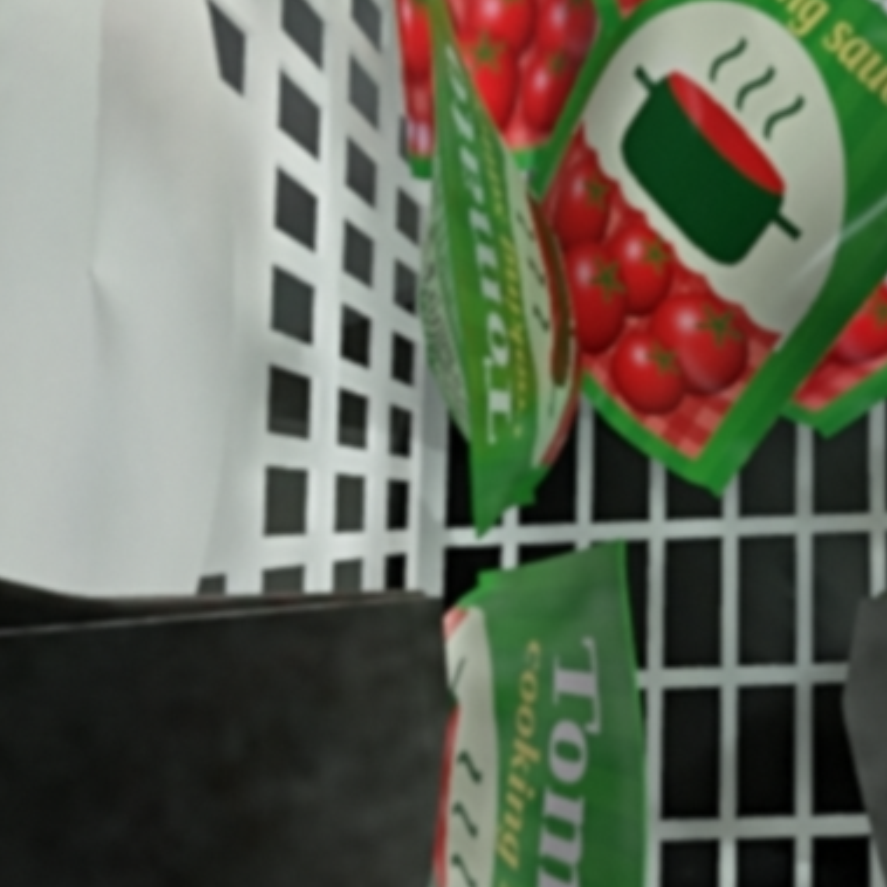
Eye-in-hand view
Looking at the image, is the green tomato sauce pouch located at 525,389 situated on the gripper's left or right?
Left for the green tomato sauce pouch located at 525,389.
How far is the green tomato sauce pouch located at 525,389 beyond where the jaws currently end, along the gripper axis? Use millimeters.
The green tomato sauce pouch located at 525,389: 148 millimeters.
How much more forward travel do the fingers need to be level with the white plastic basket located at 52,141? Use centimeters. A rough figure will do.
Roughly 9 centimeters.
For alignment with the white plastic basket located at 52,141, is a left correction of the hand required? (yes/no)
Yes
